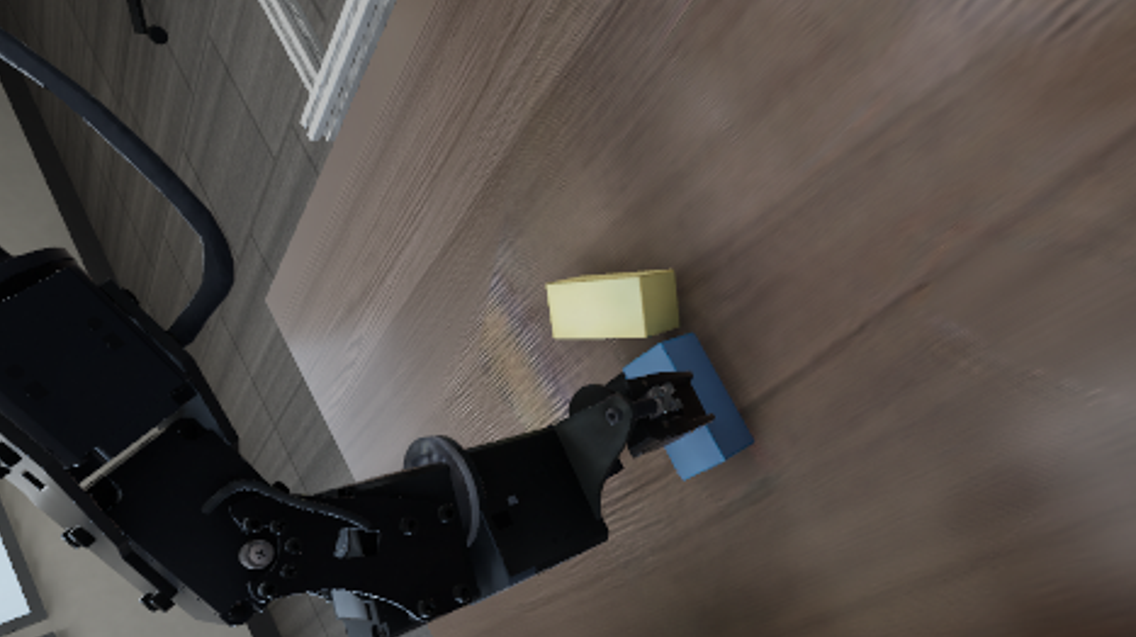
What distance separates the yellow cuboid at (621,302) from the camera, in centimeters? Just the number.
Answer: 31.4
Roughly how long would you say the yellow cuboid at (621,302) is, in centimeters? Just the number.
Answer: 6.6
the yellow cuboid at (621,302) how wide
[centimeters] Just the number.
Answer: 3.0
